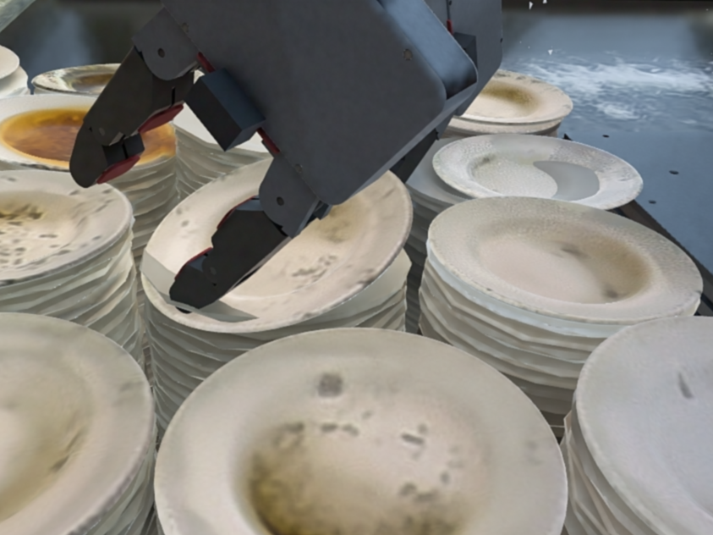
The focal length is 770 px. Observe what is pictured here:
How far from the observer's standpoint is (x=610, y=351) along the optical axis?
1.694 ft

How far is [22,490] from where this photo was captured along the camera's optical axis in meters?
0.419

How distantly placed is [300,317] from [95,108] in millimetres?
208

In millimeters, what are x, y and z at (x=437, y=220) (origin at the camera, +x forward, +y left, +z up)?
(708, -74, 43)

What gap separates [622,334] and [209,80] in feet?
1.048

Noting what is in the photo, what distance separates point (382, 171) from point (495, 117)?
2.082 ft

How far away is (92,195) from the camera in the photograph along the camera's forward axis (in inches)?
27.91

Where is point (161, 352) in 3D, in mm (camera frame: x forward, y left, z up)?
(638, 162, -70)

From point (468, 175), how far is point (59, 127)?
48.3 cm

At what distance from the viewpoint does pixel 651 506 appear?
415 mm

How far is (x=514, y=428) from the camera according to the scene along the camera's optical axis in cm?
47.4

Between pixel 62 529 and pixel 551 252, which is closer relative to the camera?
pixel 62 529

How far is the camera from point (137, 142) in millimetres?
588

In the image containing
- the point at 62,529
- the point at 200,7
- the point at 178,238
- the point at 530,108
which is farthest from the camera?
the point at 530,108

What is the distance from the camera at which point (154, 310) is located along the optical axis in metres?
0.626

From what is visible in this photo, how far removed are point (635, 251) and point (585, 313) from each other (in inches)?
6.00

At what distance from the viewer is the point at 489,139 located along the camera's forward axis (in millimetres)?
964

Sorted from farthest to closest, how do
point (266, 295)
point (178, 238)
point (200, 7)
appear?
point (178, 238), point (266, 295), point (200, 7)

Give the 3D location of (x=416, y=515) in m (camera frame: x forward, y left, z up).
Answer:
(0.440, -0.034, -0.141)

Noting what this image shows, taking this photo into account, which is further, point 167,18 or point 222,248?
point 222,248

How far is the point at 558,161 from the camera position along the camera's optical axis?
0.936 m

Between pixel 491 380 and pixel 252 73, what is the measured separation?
0.809ft

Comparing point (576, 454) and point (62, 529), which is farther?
point (576, 454)
